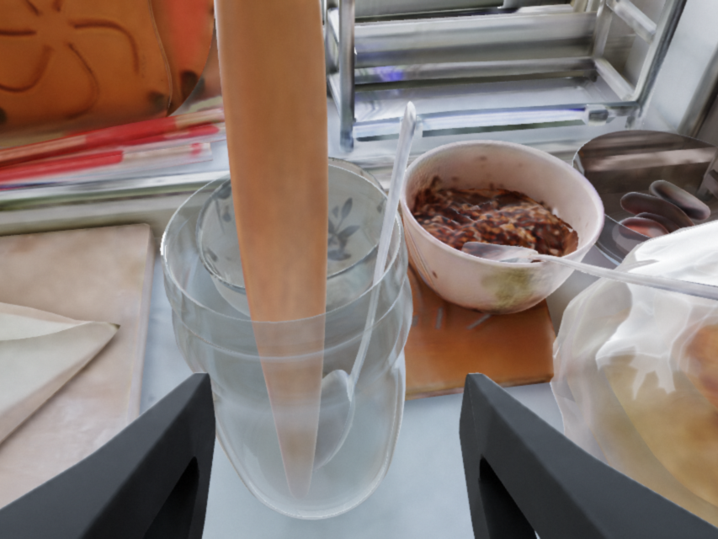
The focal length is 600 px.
If you measured straight from the red wrapped chopsticks located at x=48, y=162 to pixel x=261, y=134 with a ruler, what would you get in inches? Digits only. 11.2
Which one is deeper in the image, the triangular dough pastry located at x=23, y=356 or the red wrapped chopsticks located at x=48, y=162? red wrapped chopsticks
How far from the camera would you say pixel x=55, y=344 is in inches? Digits only. 11.9
Does the gap between the lens and the metal rack located at x=344, y=28 exceed 20 inches? Return a boolean. false
